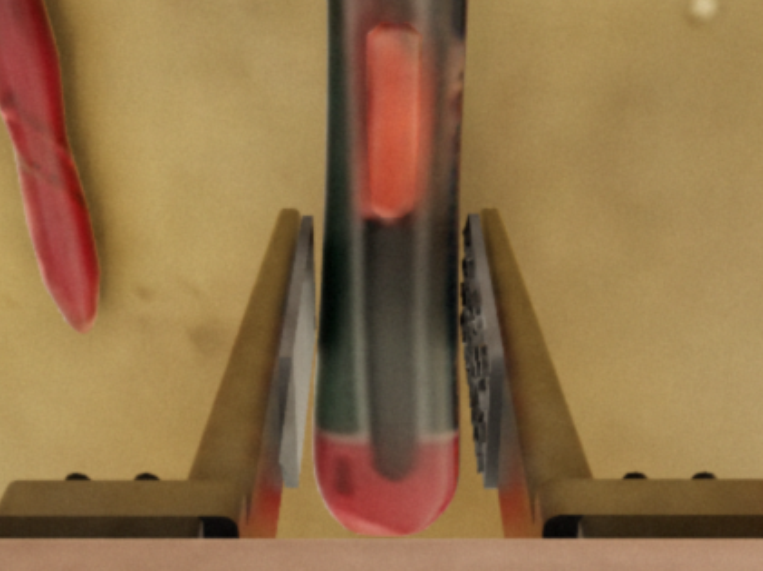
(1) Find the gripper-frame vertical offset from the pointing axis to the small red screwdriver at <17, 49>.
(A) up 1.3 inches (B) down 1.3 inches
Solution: A
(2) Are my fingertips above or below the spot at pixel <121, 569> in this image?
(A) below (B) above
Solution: B
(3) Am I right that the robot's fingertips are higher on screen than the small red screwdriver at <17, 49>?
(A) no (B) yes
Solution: A
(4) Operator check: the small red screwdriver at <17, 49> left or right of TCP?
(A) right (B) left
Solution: B
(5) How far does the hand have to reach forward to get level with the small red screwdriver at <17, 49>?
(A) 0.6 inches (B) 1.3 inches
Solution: B
